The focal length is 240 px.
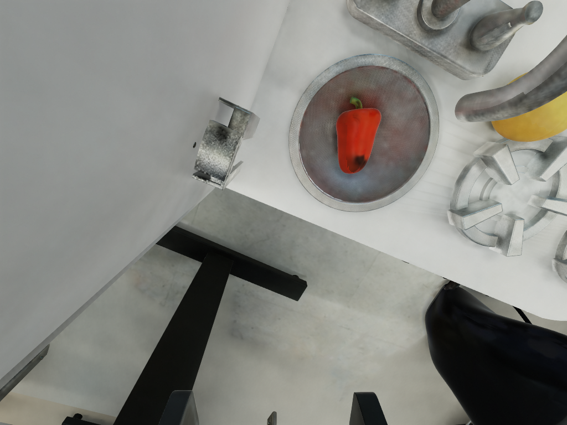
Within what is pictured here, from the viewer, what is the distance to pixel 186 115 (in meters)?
0.089

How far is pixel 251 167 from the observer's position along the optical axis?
0.267 metres

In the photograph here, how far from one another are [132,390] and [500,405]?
90.9 cm

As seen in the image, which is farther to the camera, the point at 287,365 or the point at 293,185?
the point at 287,365

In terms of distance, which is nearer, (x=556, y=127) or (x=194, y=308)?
(x=556, y=127)

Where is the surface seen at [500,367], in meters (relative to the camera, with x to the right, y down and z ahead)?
(0.578, 0.414, 0.641)

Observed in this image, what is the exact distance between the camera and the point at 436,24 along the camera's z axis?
0.210 m

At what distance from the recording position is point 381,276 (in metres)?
0.842

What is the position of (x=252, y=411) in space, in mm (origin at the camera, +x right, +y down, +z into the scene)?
(-136, 866, 1043)

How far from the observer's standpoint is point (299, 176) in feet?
0.883

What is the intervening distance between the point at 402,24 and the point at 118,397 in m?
1.448

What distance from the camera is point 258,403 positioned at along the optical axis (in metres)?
1.028

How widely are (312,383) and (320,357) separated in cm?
14.5

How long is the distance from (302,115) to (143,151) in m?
0.207

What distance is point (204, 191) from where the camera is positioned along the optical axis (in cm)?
18.0

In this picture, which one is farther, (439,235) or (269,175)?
(439,235)

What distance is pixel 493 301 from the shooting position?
2.918 feet
